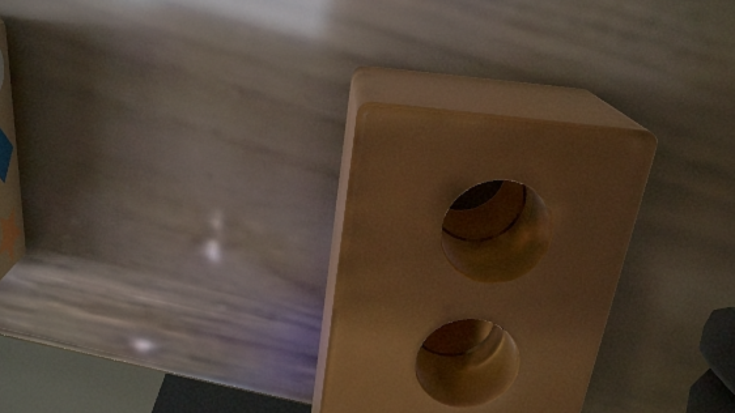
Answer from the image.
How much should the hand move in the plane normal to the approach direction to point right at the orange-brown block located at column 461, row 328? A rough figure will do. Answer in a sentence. The gripper should go 4 centimeters to the right and 5 centimeters down.
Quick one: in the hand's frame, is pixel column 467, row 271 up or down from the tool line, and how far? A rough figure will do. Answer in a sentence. The gripper's vertical error to pixel column 467, row 271, expressed in its own frame, is 2 centimeters down.
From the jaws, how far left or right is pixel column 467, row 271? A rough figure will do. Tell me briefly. Probably 3 centimeters to the right.
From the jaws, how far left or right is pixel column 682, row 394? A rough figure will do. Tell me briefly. Probably 10 centimeters to the right.
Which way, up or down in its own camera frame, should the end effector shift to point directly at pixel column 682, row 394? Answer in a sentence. That's a move down.
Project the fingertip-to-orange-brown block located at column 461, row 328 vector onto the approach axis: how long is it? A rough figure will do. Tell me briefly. Approximately 9 centimeters.
